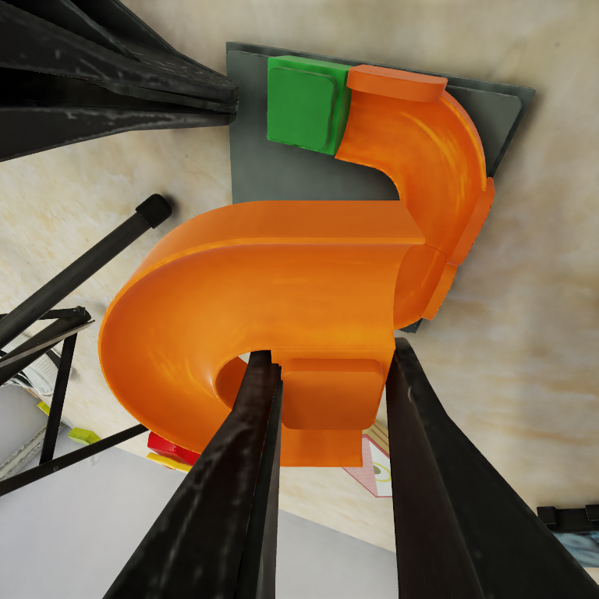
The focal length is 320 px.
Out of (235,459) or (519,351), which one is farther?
(519,351)

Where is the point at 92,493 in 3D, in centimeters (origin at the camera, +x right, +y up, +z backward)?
(-43.6, -40.8, -67.2)

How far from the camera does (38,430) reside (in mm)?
835

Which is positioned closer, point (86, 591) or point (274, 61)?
point (274, 61)

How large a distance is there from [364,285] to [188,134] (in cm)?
16.5

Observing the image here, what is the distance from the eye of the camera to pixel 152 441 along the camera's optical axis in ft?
1.575

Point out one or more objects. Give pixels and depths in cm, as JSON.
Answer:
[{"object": "lime green block", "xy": [79, 434], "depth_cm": 76.6}, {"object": "black folding stand", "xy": [22, 317], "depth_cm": 19.5}, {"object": "orange marble run bend", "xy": [395, 124], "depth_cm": 12.8}, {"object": "orange curved toy", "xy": [302, 291], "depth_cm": 8.2}]

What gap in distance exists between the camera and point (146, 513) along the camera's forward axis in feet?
1.982

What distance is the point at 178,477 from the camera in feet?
2.133

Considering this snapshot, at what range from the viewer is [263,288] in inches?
3.21

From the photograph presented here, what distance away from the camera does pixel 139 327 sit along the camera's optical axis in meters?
0.087

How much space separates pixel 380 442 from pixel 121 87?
0.284 metres

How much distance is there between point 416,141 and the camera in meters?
0.129

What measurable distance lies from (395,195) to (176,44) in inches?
5.29

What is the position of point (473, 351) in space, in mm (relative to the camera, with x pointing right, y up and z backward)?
(109, -33, -200)

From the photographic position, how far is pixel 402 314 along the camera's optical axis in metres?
0.175

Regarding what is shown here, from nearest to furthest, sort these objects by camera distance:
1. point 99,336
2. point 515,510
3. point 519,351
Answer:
point 515,510
point 99,336
point 519,351
